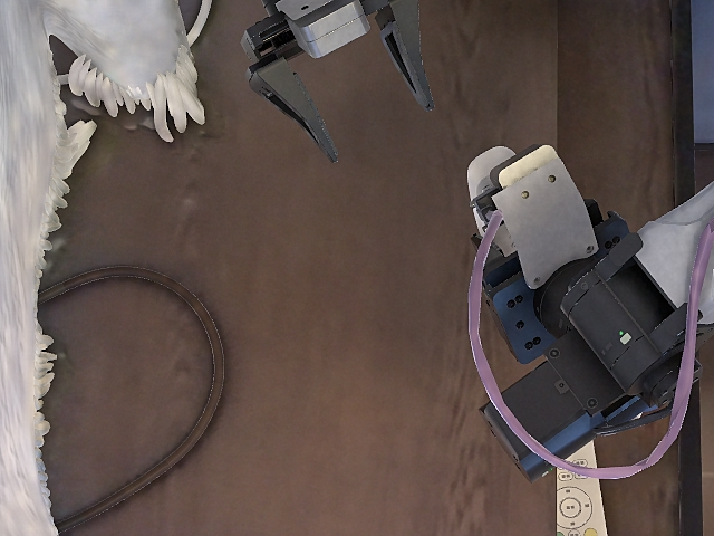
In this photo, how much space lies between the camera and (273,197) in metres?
1.531

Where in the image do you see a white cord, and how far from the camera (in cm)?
(200,22), 158.0 cm

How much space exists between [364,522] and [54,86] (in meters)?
0.392

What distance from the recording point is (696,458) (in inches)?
61.63

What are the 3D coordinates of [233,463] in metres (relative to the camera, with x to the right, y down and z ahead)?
(-0.089, 0.141, 1.454)

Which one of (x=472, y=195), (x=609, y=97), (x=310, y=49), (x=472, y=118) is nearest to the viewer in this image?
(x=310, y=49)

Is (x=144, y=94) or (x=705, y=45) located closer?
(x=144, y=94)

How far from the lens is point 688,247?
3.727ft

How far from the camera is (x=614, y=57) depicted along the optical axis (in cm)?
170.3

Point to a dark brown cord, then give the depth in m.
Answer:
(166, 466), 1.447 m

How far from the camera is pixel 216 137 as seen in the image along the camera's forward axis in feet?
5.087

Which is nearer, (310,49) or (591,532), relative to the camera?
(310,49)

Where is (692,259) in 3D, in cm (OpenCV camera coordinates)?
(18.8, -0.5, 113.5)

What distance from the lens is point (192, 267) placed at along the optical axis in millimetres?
1511

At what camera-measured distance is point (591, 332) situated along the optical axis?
117.0 centimetres

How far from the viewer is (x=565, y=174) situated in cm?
128.2

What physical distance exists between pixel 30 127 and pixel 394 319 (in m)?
0.300

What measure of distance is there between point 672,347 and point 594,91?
1.904 ft

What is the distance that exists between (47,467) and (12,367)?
4.44 inches
